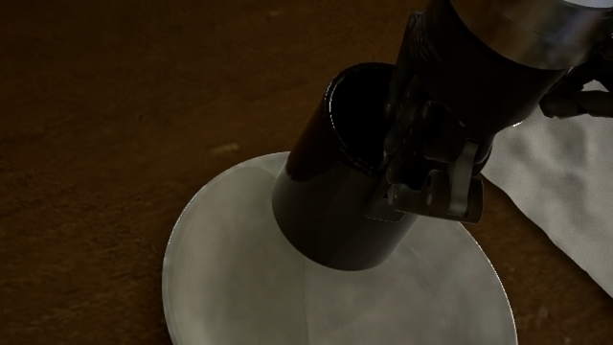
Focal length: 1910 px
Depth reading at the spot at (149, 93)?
117.1 centimetres
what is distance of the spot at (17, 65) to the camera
114.6 centimetres
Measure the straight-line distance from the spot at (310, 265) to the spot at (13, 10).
24.2 centimetres
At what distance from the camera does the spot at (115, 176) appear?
112.7 centimetres
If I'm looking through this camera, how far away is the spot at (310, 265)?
113.0 centimetres
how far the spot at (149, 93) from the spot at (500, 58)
34.2 centimetres
